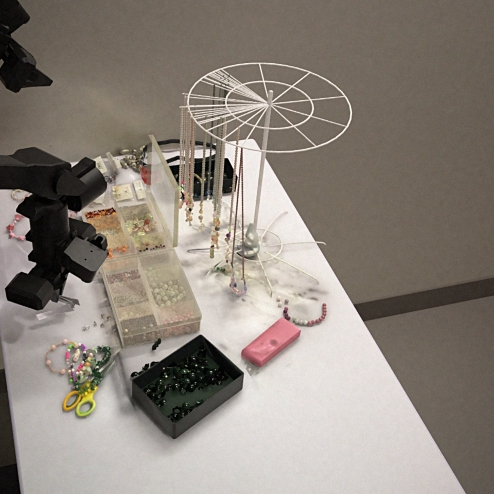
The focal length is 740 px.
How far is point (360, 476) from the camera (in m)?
1.04
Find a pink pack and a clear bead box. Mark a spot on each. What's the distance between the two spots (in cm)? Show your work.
Pink pack: at (275, 339), depth ≈ 119.8 cm
Clear bead box: at (136, 301), depth ≈ 121.8 cm
Offset in the image plane ≈ 23.6 cm
Depth offset = 121.8 - 119.8 = 2.0 cm
Distance = √(offset in the image plane² + depth offset²) = √(23.6² + 2.0²) = 23.7 cm
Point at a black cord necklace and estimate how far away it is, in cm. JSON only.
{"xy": [139, 164], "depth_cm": 154.3}
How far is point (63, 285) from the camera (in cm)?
118.4
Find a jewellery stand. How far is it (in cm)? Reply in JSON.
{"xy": [250, 242], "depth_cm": 134.8}
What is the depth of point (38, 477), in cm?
102.3
